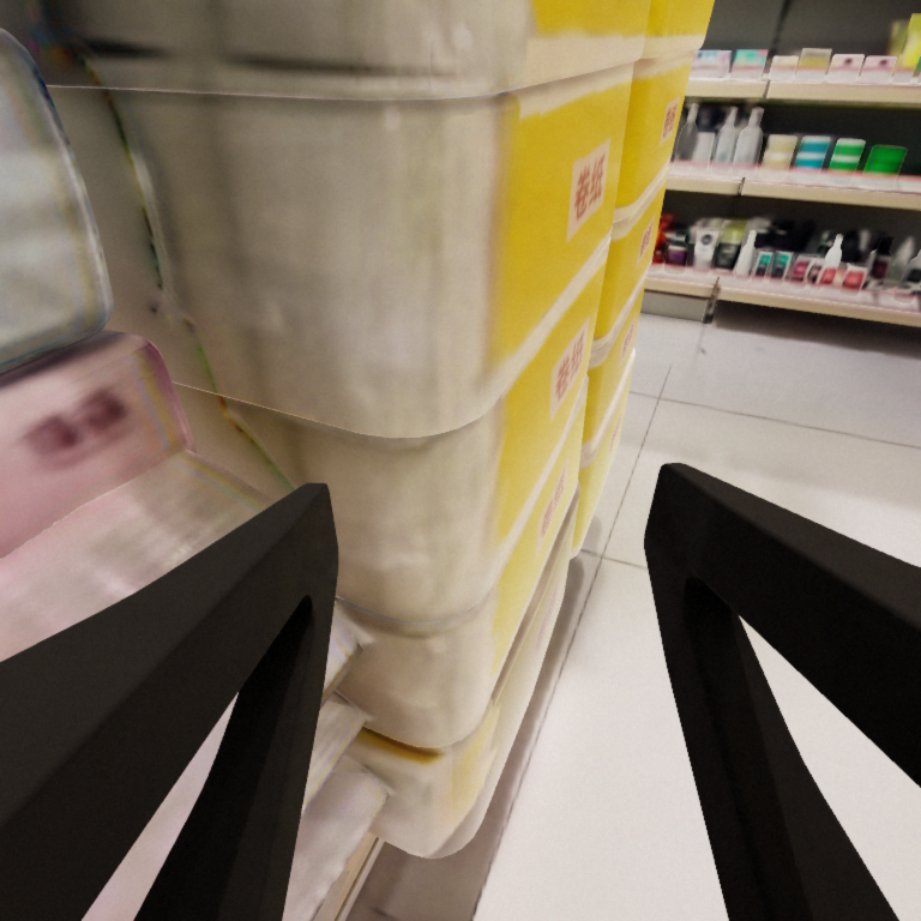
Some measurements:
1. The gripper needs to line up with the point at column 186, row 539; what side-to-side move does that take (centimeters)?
About 11 centimeters left, I think.
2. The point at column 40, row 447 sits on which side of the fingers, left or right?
left
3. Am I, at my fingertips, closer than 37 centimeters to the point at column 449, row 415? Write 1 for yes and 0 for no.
1
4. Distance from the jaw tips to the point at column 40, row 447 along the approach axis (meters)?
0.09 meters ahead.
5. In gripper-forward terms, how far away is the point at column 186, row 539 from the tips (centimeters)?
11 centimeters in the pointing direction.
